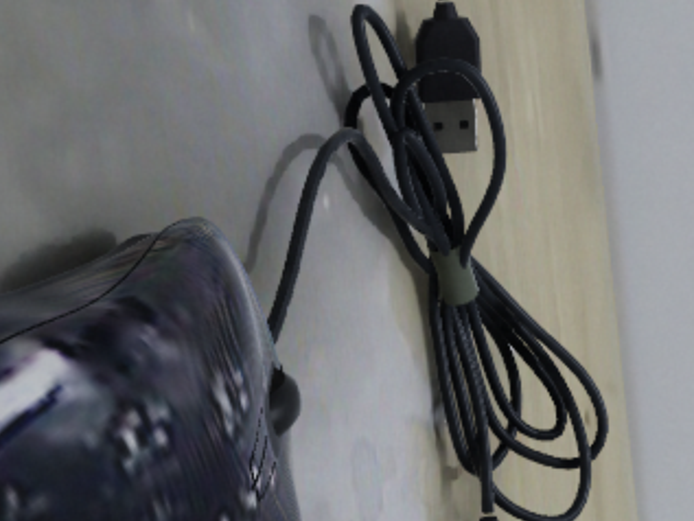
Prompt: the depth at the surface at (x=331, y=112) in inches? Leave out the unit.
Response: 12.7

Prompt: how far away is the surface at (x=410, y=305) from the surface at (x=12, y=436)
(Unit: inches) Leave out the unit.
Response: 7.4

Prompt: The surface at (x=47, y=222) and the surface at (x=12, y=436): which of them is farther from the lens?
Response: surface at (x=47, y=222)

